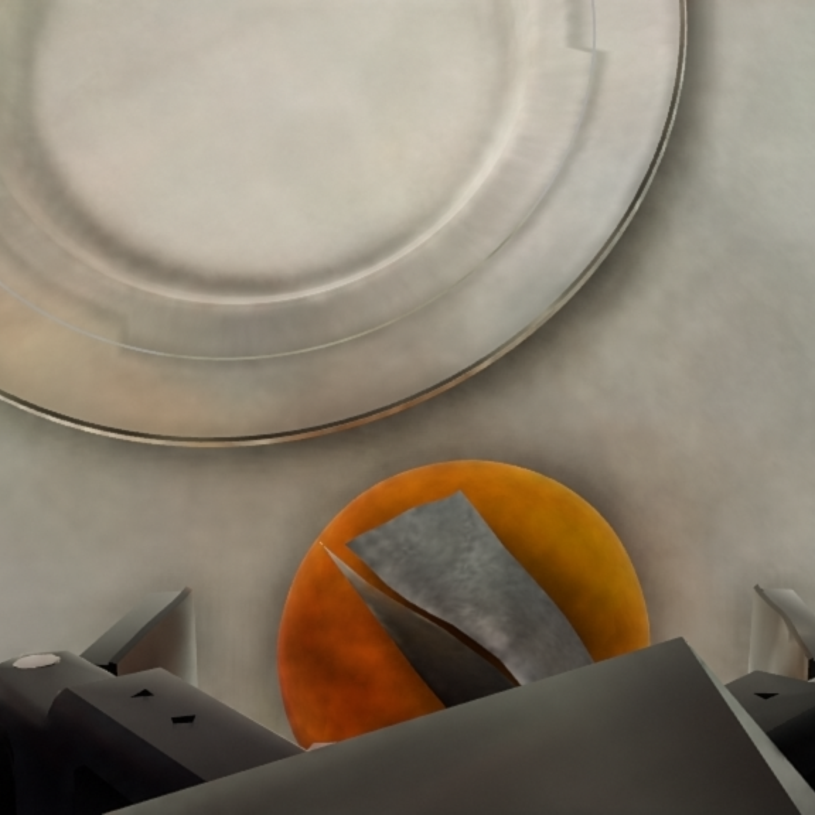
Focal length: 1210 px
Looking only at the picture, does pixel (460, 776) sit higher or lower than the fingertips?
lower

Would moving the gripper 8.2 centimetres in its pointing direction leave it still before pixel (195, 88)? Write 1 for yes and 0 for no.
0

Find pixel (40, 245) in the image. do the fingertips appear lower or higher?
lower

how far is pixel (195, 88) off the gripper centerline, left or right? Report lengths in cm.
left: 5.3

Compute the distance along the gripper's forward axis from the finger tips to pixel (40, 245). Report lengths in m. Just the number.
0.016

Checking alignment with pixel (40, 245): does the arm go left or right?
left

